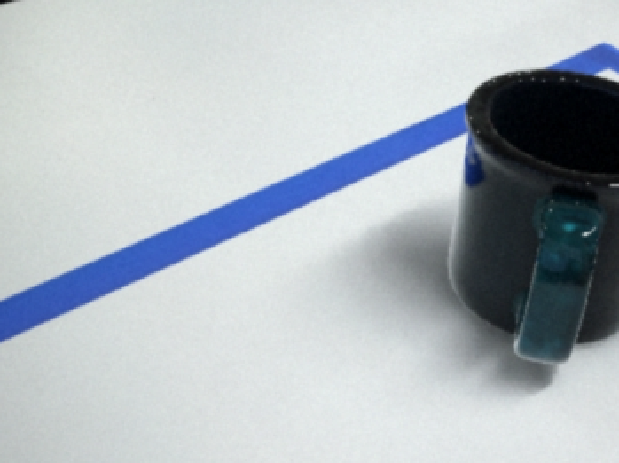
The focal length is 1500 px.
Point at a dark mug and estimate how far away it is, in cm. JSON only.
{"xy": [527, 226], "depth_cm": 65.6}
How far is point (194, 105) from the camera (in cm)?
81.8
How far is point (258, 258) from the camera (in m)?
0.709
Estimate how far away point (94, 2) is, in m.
0.901
